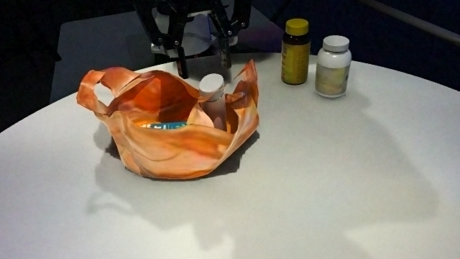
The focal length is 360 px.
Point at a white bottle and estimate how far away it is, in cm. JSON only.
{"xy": [328, 85], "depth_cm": 60.8}
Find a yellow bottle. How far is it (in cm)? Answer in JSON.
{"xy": [300, 57], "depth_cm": 63.0}
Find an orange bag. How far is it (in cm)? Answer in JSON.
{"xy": [169, 94], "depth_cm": 60.1}
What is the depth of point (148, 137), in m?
0.42
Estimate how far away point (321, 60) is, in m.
0.59
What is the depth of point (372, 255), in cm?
38.2
